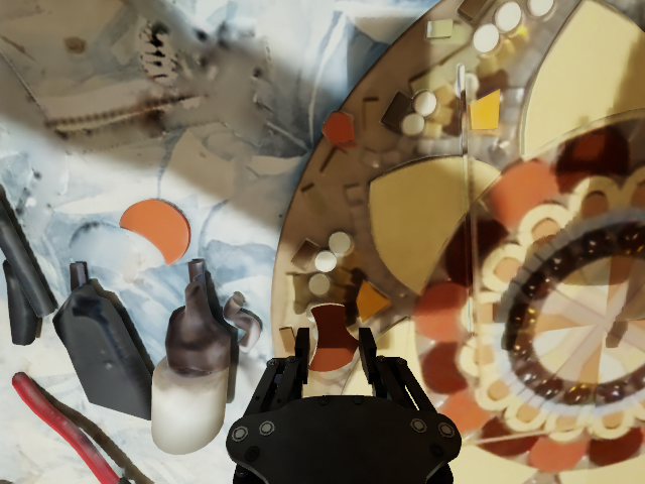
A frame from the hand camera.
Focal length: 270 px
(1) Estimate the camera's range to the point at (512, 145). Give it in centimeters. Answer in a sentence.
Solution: Along the camera's viewing axis, the point at (512, 145) is 18.0 cm out.
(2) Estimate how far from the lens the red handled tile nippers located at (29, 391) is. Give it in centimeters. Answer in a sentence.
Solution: The distance from the camera to the red handled tile nippers located at (29, 391) is 22.4 cm.
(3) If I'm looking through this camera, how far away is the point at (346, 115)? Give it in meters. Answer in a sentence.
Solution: Measured from the camera, the point at (346, 115) is 0.171 m away.
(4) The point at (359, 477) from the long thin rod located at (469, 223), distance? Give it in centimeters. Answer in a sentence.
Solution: Measured in 3D, the distance from the point at (359, 477) to the long thin rod located at (469, 223) is 15.9 cm.
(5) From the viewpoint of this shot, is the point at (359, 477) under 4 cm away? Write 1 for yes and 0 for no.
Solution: 0
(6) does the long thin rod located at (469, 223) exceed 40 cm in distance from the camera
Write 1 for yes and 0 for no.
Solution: 0
